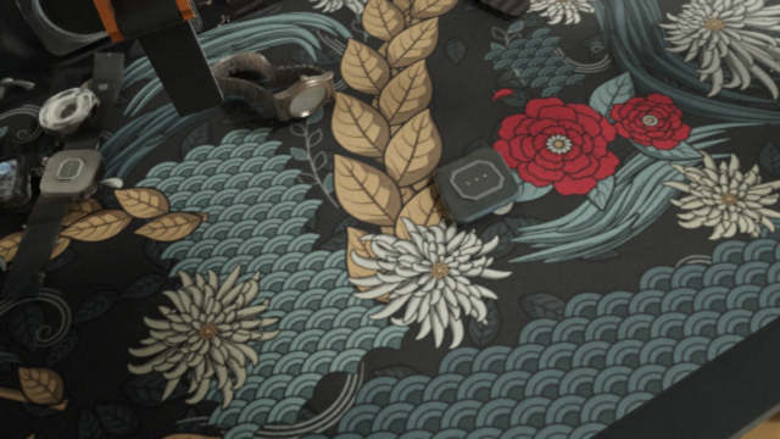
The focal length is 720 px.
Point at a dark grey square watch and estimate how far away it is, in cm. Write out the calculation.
Pixel: (477, 193)
Edge pixels: (442, 201), (509, 169)
Span in the image = √((509 − 442)² + (201 − 169)²) = 74 px
Real span ≈ 4.1 cm
Distance from the camera = focal length × real span / span in the image = 720 × 4.1 / 74 = 39.9 cm
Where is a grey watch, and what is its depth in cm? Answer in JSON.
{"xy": [74, 171], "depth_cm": 40.3}
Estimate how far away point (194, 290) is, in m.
0.362
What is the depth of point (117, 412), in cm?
32.6
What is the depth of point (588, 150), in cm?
39.8
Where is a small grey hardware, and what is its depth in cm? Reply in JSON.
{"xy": [28, 85], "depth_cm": 46.2}
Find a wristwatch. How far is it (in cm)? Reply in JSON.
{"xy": [306, 98], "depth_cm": 41.0}
